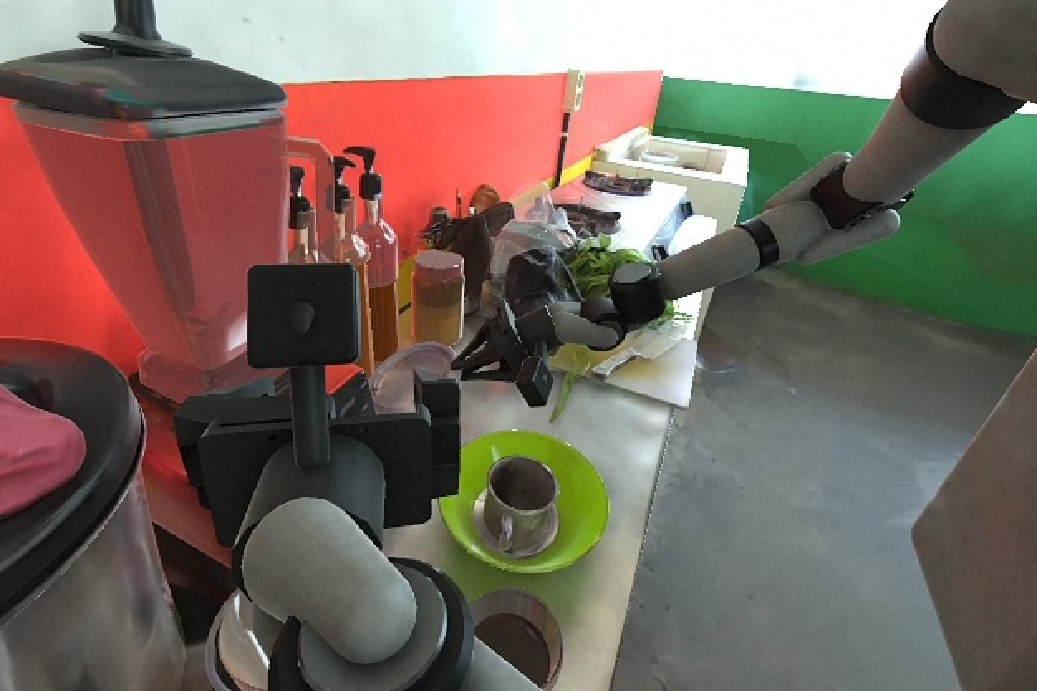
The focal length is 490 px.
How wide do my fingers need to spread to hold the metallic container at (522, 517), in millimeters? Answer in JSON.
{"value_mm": 92}
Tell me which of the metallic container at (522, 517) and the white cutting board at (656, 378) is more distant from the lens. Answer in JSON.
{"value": "white cutting board"}
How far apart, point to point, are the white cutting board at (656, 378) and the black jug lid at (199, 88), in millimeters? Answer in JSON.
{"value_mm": 696}
